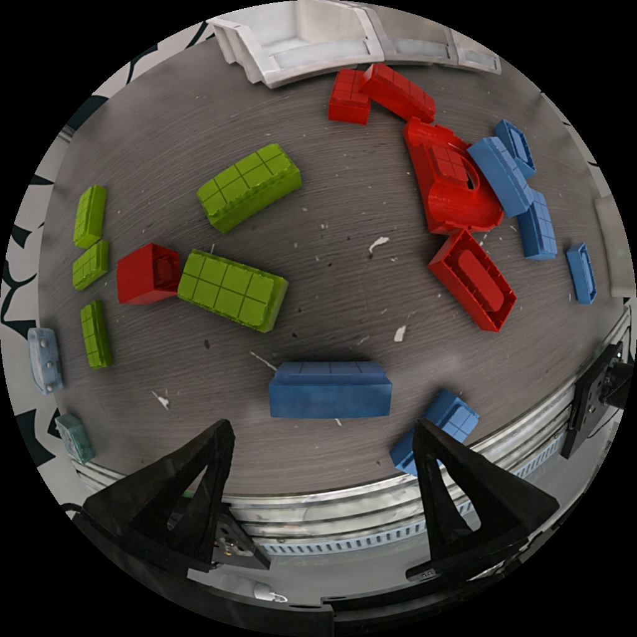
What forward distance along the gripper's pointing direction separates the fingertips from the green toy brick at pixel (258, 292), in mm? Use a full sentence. Counting only the direction the gripper points, the green toy brick at pixel (258, 292) is ahead of the jaw tips by 44 mm.
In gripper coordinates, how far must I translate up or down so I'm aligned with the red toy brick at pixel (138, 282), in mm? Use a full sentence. In the gripper frame, the vertical correction needed to align with the red toy brick at pixel (138, 282) is 66 mm up.
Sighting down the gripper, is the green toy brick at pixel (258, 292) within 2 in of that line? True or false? False.
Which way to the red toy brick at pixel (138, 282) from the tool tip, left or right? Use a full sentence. Relative to my fingers, the red toy brick at pixel (138, 282) is on my left.
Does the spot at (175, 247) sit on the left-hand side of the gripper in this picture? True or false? True.
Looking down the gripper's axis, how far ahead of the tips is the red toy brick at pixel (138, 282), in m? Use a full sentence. For the fingertips to be even with the red toy brick at pixel (138, 282), the arm must advance 0.04 m.
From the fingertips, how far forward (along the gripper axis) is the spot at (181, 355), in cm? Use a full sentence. The along-axis distance from the fingertips to the spot at (181, 355) works out to 5 cm.
